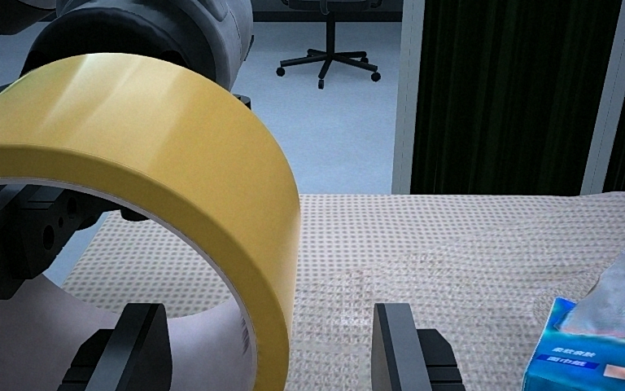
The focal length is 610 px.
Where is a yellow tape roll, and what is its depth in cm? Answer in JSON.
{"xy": [213, 165], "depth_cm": 11.5}
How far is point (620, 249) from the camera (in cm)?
62.1
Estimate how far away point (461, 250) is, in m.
0.620
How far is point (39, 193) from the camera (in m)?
0.164
